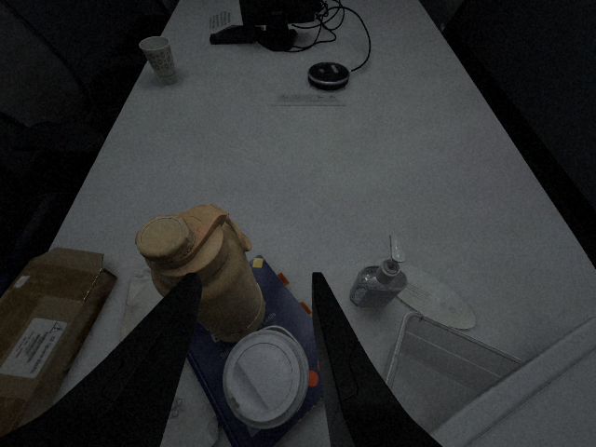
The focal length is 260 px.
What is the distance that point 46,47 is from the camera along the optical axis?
1.05 metres

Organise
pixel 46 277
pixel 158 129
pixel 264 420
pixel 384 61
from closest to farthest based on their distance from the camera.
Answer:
pixel 264 420, pixel 46 277, pixel 158 129, pixel 384 61

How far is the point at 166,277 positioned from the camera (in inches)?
8.60

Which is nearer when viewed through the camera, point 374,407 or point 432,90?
point 374,407

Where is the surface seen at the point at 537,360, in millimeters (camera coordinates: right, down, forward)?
(292, 167, 322)

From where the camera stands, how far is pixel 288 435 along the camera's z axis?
14.88 inches

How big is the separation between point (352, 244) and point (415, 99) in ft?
1.93

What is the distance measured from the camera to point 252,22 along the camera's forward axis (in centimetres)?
100.2

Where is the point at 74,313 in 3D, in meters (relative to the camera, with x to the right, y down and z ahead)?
(-0.357, 0.143, 0.422)

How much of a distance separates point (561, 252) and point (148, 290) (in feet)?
2.67

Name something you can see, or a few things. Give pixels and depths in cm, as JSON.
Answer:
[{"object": "clear pump bottle", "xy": [371, 287], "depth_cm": 39.4}, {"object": "black round conference puck", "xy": [326, 72], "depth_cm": 85.7}, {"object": "open paper cup", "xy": [163, 57], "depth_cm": 79.7}]

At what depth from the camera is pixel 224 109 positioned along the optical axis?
31.60 inches

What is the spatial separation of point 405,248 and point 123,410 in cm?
54.5

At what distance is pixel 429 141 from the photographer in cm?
73.0

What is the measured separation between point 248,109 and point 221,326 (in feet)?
2.23

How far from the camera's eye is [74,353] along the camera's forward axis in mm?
424

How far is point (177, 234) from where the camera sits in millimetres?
206

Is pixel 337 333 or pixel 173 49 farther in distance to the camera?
pixel 173 49
